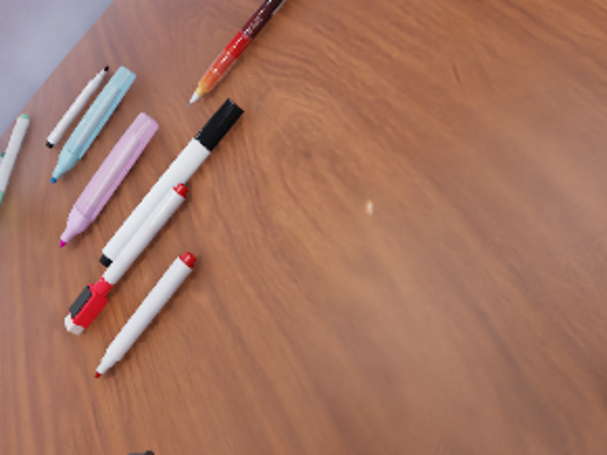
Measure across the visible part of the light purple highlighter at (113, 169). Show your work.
Physical size ≈ 10.8 cm
Edge pixels: (60, 246), (150, 117)
Size in the image = sqrt((150 - 60)^2 + (246 - 117)^2) = 157 px
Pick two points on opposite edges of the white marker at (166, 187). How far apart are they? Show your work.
Physical size ≈ 9.3 cm
Edge pixels: (102, 265), (202, 145)
Size in the image = sqrt((202 - 102)^2 + (265 - 145)^2) = 156 px
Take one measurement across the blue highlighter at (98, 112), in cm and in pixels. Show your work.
Physical size ≈ 10.8 cm
Edge pixels: (52, 181), (129, 69)
Size in the image = sqrt((129 - 52)^2 + (181 - 69)^2) = 136 px
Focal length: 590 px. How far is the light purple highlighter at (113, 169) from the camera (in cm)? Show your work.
Depth = focal length * physical size / size in the image = 590 * 10.8 / 157 = 40.6 cm
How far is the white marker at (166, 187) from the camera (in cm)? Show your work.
Depth = focal length * physical size / size in the image = 590 * 9.3 / 156 = 35.2 cm
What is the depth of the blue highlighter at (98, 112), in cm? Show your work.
Depth = focal length * physical size / size in the image = 590 * 10.8 / 136 = 46.9 cm
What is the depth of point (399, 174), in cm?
24.1
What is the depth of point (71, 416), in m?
0.32
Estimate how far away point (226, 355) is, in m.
0.26
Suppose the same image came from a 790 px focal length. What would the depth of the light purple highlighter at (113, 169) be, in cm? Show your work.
Depth = focal length * physical size / size in the image = 790 * 10.8 / 157 = 54.3 cm
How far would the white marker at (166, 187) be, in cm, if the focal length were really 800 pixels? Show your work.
Depth = focal length * physical size / size in the image = 800 * 9.3 / 156 = 47.7 cm
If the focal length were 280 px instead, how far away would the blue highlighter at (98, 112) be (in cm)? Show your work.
Depth = focal length * physical size / size in the image = 280 * 10.8 / 136 = 22.2 cm
